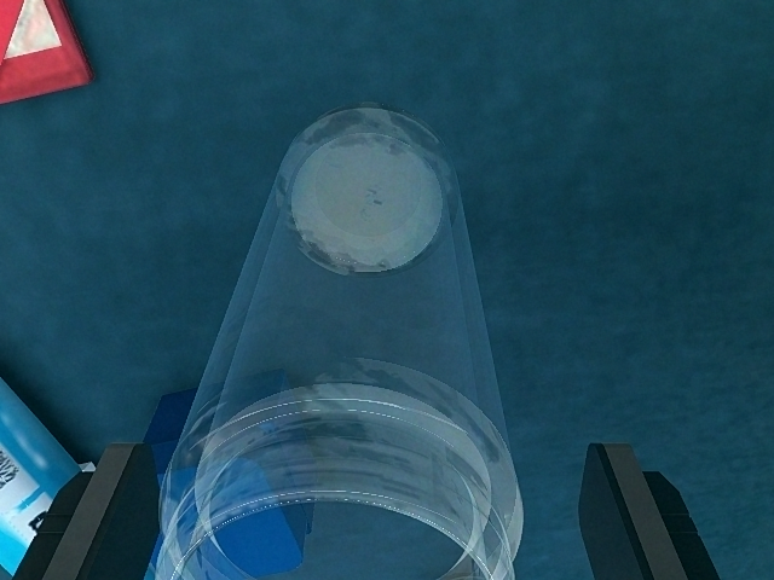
Q1. What horizontal-and-vertical displacement aligns the gripper with the clear cylindrical container seen at 341,313? A rough figure will do.
A1. Left 0.01 metres and up 0.03 metres.

Q2. side-to-side offset of the spot at 658,129 from fingertips
A rough figure will do.
A2. Right 0.10 metres.

Q3. Estimate how far the spot at 514,209 sits to the left or right of the gripper tips. A rough figure will do.
A3. Right 0.05 metres.

Q4. quick check: the spot at 536,512 left or right of the tool tip
A4. Right.

Q5. From the tips of the fingers, how far forward along the approach axis is the spot at 658,129? A rough figure will do.
A5. 0.15 metres.

